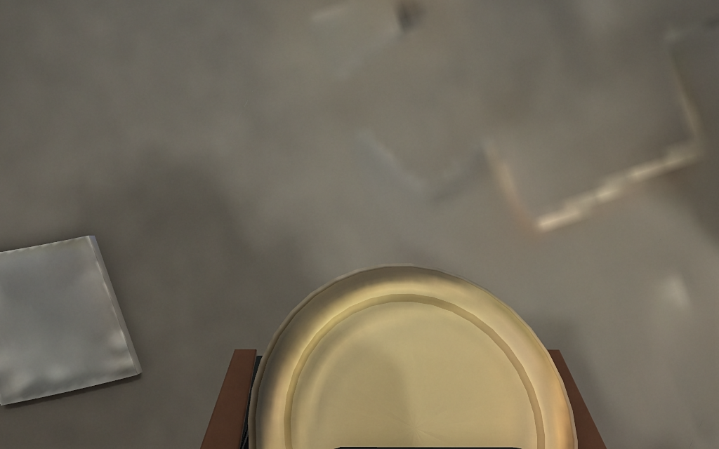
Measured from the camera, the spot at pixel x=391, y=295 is 0.118 metres away.
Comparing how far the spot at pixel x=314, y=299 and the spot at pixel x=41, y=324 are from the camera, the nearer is the spot at pixel x=314, y=299.
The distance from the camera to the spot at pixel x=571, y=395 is 0.140 metres.
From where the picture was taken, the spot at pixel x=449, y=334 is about 0.117 metres away.
